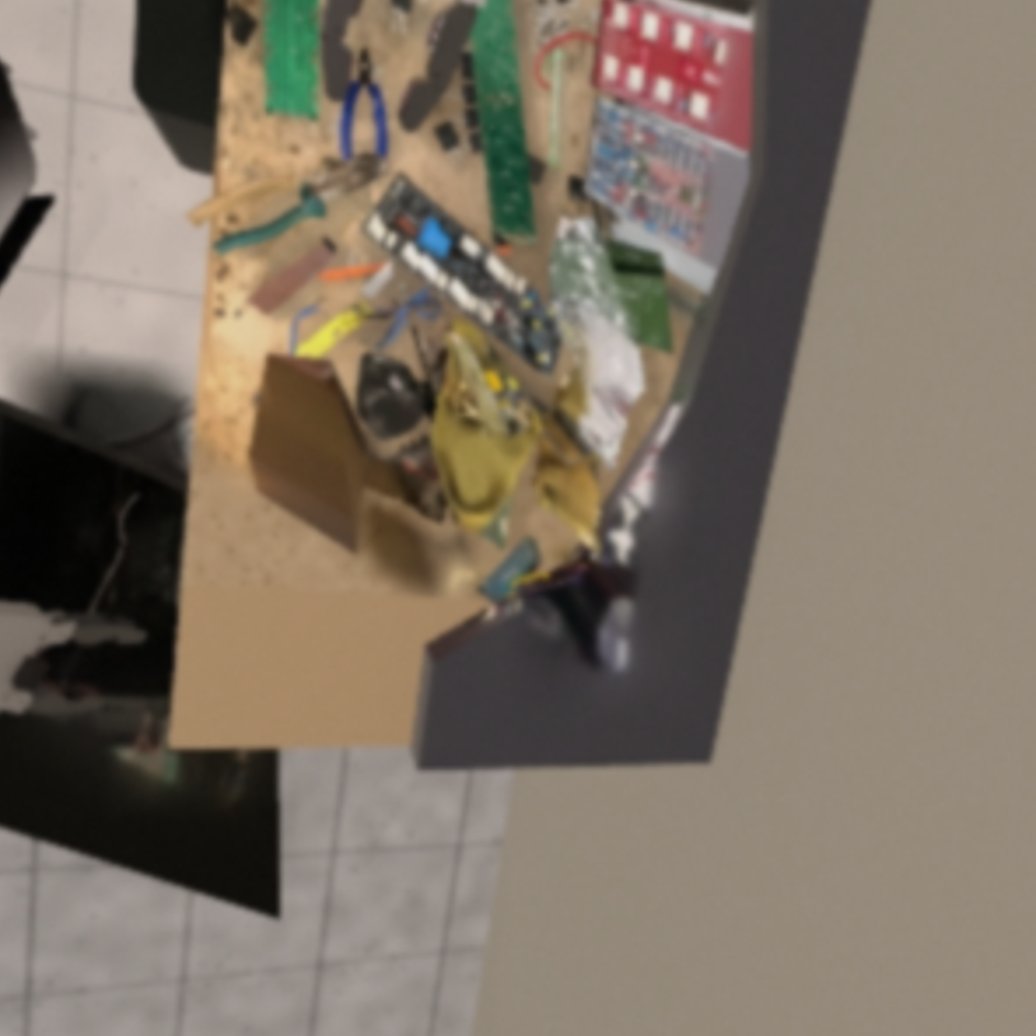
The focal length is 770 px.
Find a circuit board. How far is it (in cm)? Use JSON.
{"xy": [680, 166], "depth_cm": 89.3}
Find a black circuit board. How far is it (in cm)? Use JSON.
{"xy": [411, 215], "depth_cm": 83.7}
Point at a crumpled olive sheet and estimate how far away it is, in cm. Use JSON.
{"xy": [495, 463], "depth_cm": 86.6}
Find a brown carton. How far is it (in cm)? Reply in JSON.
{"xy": [323, 449], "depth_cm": 79.7}
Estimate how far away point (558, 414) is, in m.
0.876
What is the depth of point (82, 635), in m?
1.089
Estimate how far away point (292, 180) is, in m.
0.780
